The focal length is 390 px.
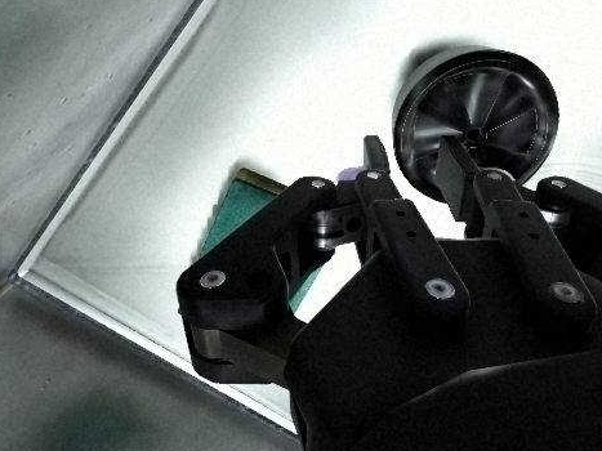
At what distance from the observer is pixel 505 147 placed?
0.196 m

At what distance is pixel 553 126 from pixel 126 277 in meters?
0.295

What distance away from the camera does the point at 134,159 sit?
25.2cm

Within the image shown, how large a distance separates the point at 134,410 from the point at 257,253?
0.264 m

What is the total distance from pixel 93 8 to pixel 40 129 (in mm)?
59

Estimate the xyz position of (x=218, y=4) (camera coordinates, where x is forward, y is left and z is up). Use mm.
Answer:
(193, 41, 116)

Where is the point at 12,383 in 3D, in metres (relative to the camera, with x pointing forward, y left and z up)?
(0.277, 0.169, -0.089)

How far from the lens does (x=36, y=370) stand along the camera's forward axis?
11.34 inches

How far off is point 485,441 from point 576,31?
22.7cm

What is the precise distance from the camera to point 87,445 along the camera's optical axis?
0.282 m

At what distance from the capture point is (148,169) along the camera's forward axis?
25.5 cm

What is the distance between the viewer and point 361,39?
0.194 m

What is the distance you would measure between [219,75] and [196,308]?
16.5 centimetres

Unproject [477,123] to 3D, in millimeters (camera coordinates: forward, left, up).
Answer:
(186, -93, 54)

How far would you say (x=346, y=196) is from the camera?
0.414 ft

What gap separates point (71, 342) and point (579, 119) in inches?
14.32

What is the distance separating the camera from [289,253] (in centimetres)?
11.0

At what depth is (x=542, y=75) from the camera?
16.9cm
